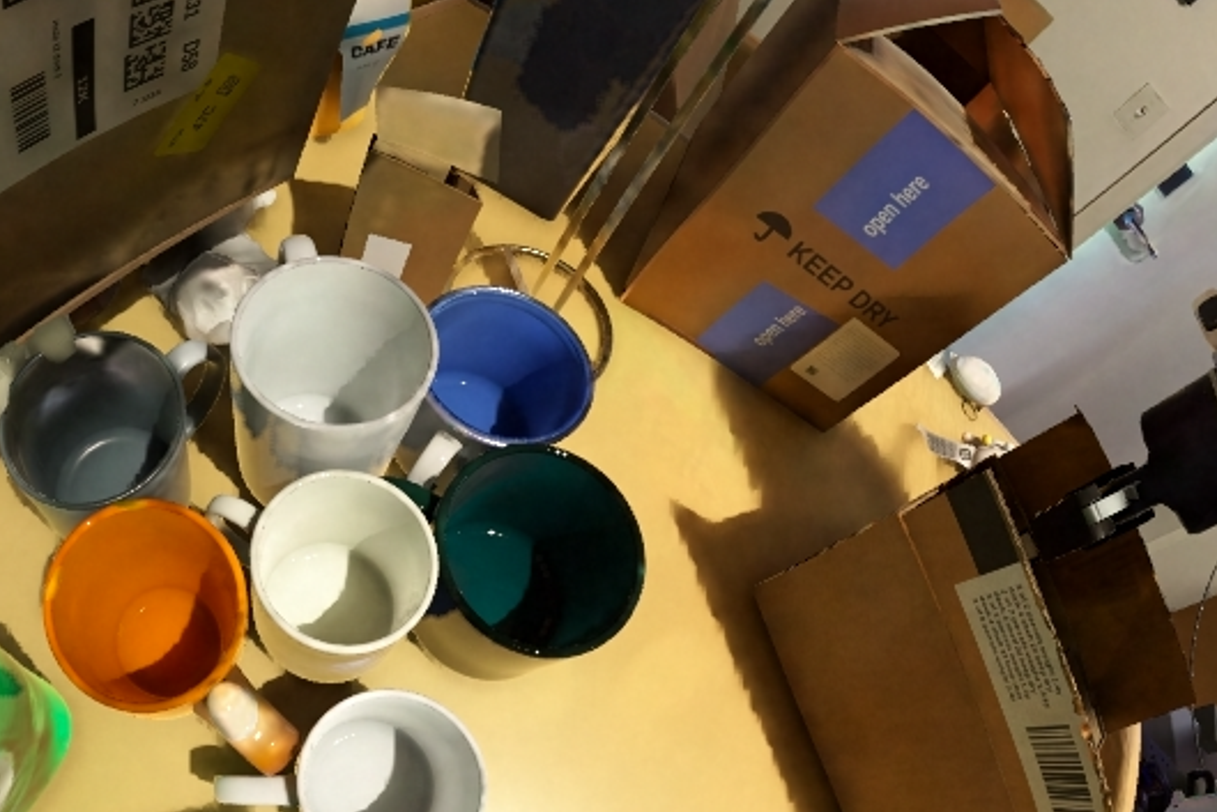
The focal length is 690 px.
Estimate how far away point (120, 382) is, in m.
0.291
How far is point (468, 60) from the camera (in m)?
0.591
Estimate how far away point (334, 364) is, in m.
0.356
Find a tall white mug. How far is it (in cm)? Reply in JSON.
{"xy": [330, 336], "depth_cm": 33.5}
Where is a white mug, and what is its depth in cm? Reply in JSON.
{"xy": [330, 532], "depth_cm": 34.0}
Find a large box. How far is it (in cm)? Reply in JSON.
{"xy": [785, 251], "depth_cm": 43.1}
